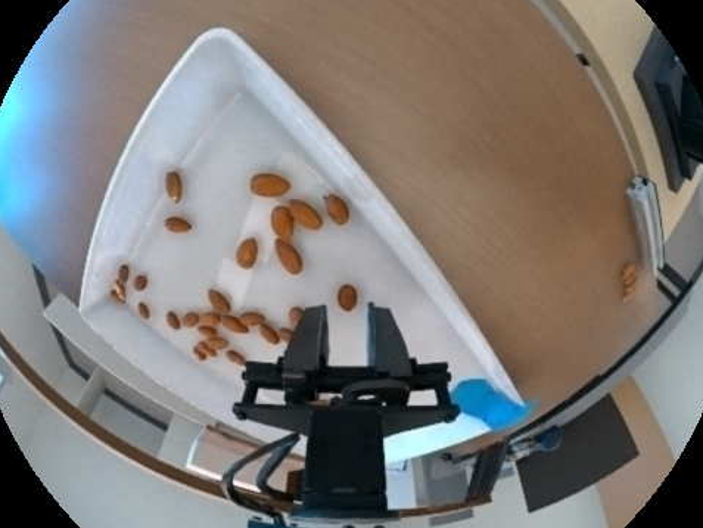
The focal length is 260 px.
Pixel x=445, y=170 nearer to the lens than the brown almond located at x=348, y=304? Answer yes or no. yes
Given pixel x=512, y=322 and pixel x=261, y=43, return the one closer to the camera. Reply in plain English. When pixel x=512, y=322 and pixel x=261, y=43 are compared by distance to the camera, the closer is pixel x=261, y=43.
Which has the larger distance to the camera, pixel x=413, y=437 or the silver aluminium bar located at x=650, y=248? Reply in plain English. Between pixel x=413, y=437 and the silver aluminium bar located at x=650, y=248, the one lying at greater depth is pixel x=413, y=437.
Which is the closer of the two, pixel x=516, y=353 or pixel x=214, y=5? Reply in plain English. In the comparison between pixel x=516, y=353 and pixel x=214, y=5, the closer to the camera is pixel x=214, y=5.
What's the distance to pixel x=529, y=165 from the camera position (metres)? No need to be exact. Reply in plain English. The camera sees pixel x=529, y=165 at a depth of 0.12m.
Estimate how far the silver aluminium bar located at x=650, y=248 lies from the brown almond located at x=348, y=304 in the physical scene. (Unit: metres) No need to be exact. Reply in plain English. Straight-line distance, the brown almond located at x=348, y=304 to the silver aluminium bar located at x=650, y=248: 0.27m.
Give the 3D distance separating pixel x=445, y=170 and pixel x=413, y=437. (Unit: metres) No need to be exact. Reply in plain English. The 3D distance between pixel x=445, y=170 and pixel x=413, y=437 comes to 0.30m.
